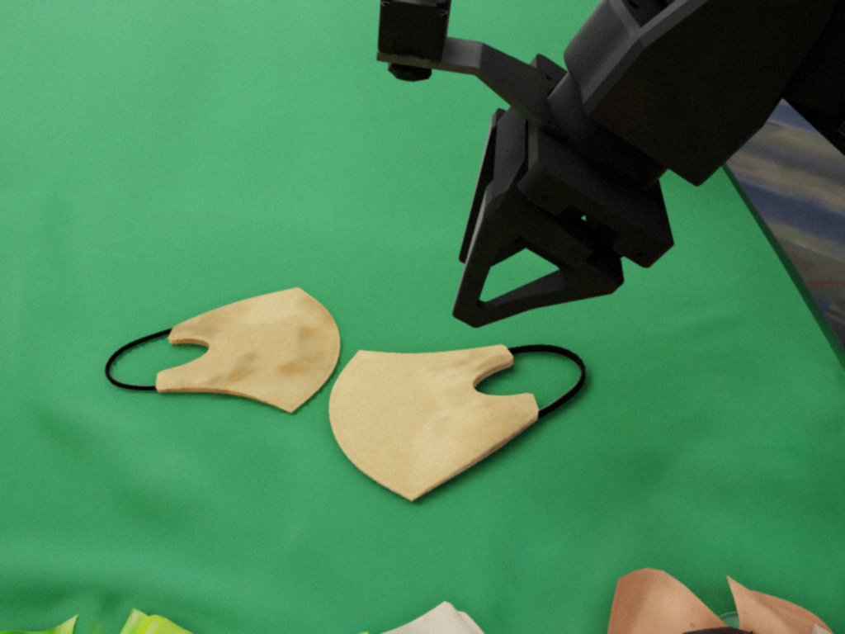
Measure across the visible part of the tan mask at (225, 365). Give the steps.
Real size ~ 13.4 cm
Edge pixels: (133, 389), (339, 337)
Size in the image = sqrt((339 - 133)**2 + (389 - 337)**2) = 212 px
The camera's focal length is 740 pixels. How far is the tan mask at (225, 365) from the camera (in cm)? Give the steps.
Distance from the camera = focal length * real size / size in the image = 740 * 13.4 / 212 = 46.8 cm
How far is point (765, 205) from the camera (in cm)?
181.1
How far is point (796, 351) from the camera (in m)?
0.447
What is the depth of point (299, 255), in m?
0.566
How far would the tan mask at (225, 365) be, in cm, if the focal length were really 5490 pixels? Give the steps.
Distance from the camera = focal length * real size / size in the image = 5490 * 13.4 / 212 = 347.0 cm
